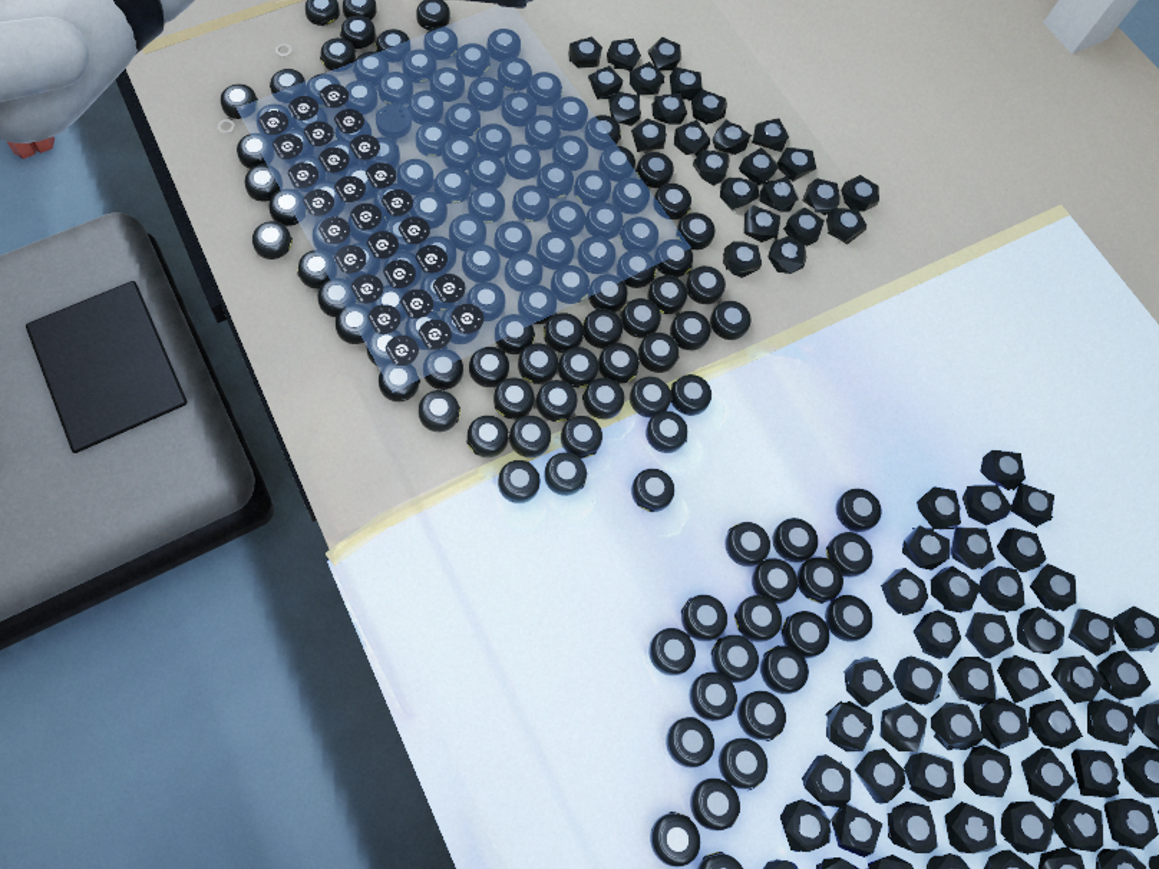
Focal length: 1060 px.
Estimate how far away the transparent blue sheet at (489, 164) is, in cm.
87.6
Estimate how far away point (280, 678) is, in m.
1.390
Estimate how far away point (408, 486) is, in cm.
73.9
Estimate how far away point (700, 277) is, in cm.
80.6
